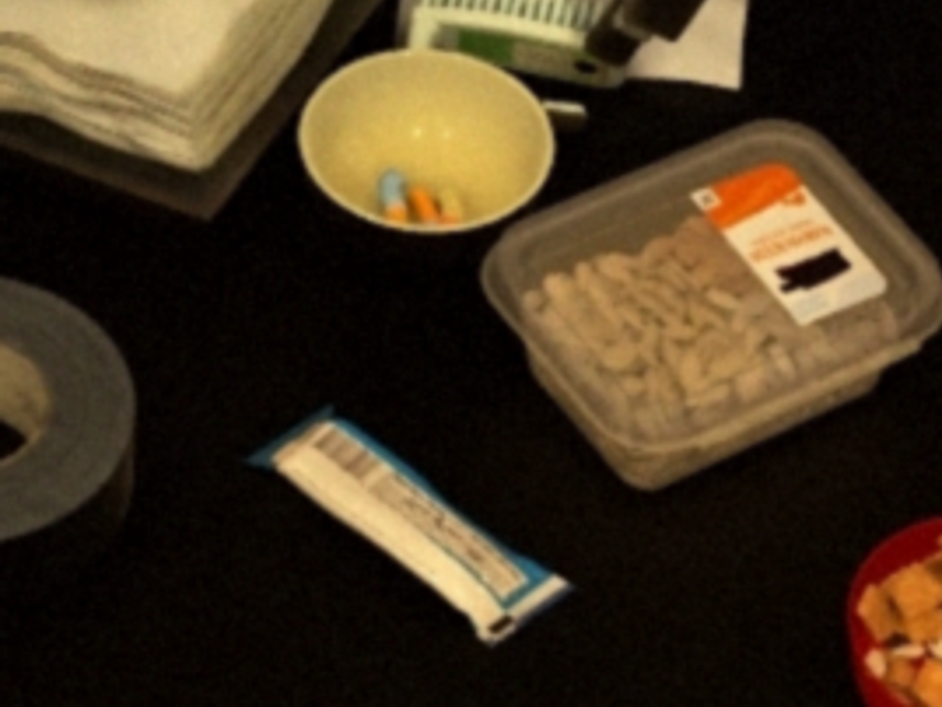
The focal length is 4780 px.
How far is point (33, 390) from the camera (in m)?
2.06
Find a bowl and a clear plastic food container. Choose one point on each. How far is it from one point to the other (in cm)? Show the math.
Bowl: at (404, 117), depth ≈ 220.5 cm
Clear plastic food container: at (628, 306), depth ≈ 209.8 cm
Offset across the image ≈ 13.9 cm
Depth offset = 220.5 − 209.8 = 10.7 cm
Total distance = √(offset across the image² + depth offset²) = √(13.9² + 10.7²) = 17.5 cm
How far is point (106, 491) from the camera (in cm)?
202.4
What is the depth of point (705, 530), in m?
2.10
